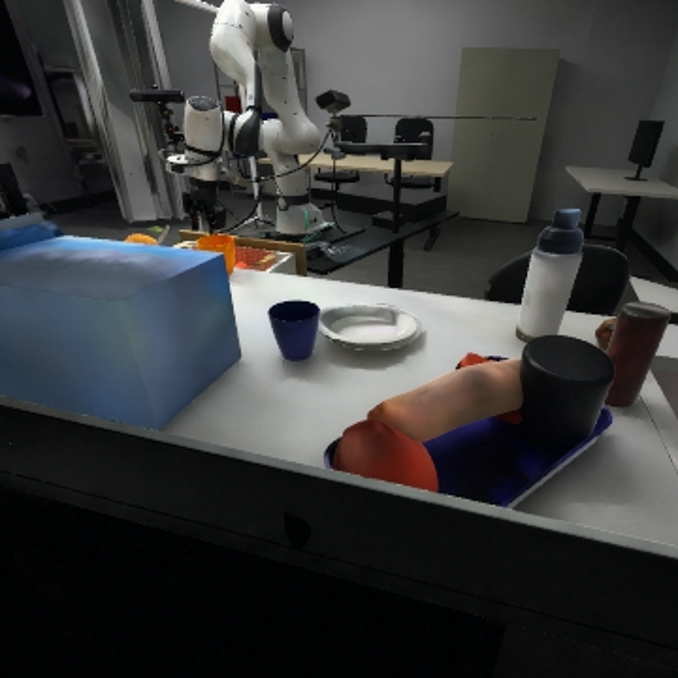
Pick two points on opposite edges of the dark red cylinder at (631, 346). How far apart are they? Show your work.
True size ≈ 15.1 cm
Endpoints: (608, 404), (649, 303)
Size in pixels = √((649 - 608)² + (404 - 303)²) = 109 px
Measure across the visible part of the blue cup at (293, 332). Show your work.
True size ≈ 10.2 cm
Endpoints: (293, 299), (293, 361)
Size in pixels = 361 - 299 = 62 px
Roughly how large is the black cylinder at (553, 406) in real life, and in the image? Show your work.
True size ≈ 14.1 cm
Endpoints: (540, 447), (576, 339)
Size in pixels = √((576 - 540)² + (447 - 339)²) = 114 px
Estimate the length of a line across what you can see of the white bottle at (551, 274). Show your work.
True size ≈ 7.5 cm
Endpoints: (529, 268), (574, 282)
Size in pixels = √((574 - 529)² + (282 - 268)²) = 47 px
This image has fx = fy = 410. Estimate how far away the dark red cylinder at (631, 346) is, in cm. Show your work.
Depth = focal length × true size / size in pixels = 410 × 15.1 / 109 = 56.8 cm
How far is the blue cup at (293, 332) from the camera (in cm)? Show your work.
Depth = focal length × true size / size in pixels = 410 × 10.2 / 62 = 67.5 cm
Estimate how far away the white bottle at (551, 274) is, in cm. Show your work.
Depth = focal length × true size / size in pixels = 410 × 7.5 / 47 = 65.4 cm
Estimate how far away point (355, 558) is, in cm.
37.5
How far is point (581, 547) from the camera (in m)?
0.301
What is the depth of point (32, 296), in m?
0.451
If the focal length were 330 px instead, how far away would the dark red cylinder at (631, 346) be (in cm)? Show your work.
Depth = focal length × true size / size in pixels = 330 × 15.1 / 109 = 45.7 cm
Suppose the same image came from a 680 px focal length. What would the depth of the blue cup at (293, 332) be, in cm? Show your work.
Depth = focal length × true size / size in pixels = 680 × 10.2 / 62 = 111.9 cm
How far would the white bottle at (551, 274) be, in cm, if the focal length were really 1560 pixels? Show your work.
Depth = focal length × true size / size in pixels = 1560 × 7.5 / 47 = 248.9 cm
